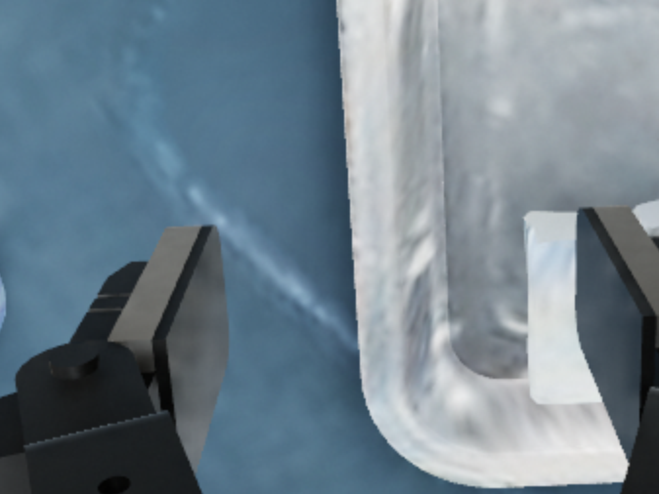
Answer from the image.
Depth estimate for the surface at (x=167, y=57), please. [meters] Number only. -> 0.281
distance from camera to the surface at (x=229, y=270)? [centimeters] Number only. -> 30.5
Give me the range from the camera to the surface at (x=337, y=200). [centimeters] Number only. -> 29.5
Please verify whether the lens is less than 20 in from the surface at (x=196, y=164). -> yep
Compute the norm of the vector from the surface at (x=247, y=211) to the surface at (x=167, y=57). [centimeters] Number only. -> 4.8
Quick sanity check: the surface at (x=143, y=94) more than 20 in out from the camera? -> nope
